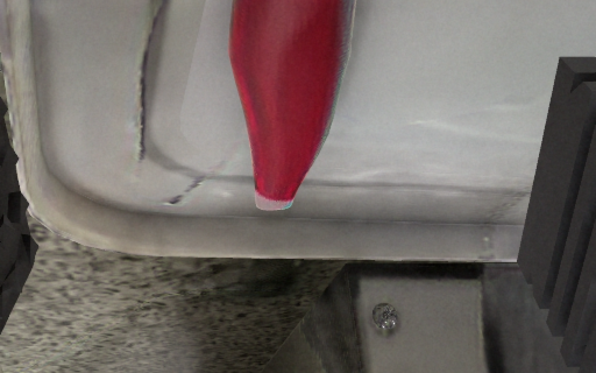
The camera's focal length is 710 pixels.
[request] Test item: indicate whether the surface at 200,19 is located left or right of the gripper.
[reply] Left.
[request] How big is the sideways gap from the hand to the surface at 526,15, and which way, in cm? A rough figure will do. Spell it out.
[reply] Right: five centimetres.
[request] right of the claw: the surface at 332,314? (yes/no)
[reply] Yes.
